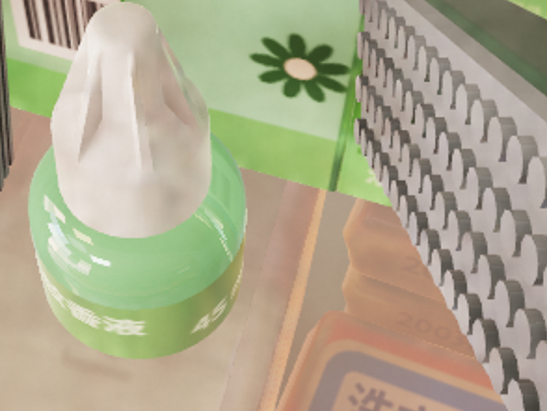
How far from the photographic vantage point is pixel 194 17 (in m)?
0.19

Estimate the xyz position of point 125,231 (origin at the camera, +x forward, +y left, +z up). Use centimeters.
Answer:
(17.3, 2.5, -0.4)

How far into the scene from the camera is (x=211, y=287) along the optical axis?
0.616 ft

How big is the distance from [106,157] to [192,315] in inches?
1.66

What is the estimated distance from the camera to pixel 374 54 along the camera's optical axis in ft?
0.36

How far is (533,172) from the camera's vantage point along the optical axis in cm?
6.6

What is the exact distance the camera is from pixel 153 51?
0.496ft

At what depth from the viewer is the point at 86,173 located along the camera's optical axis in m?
0.16

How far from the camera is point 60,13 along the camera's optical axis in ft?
0.66

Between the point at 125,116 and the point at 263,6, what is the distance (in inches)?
1.58

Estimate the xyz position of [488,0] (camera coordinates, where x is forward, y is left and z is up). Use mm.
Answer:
(96, -19, 19)

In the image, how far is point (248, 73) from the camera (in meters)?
0.20

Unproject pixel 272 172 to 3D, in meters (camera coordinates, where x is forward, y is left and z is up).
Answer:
(0.226, 0.000, 0.007)

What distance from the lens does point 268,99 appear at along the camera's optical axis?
0.676 ft
